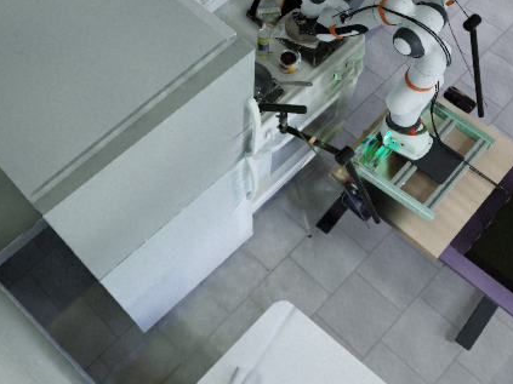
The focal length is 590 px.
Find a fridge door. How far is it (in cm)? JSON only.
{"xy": [146, 268], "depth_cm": 236.5}
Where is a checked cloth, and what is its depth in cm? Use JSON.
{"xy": [280, 32], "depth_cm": 265.4}
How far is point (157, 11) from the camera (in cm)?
180.8
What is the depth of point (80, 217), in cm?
166.6
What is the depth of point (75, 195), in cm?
156.0
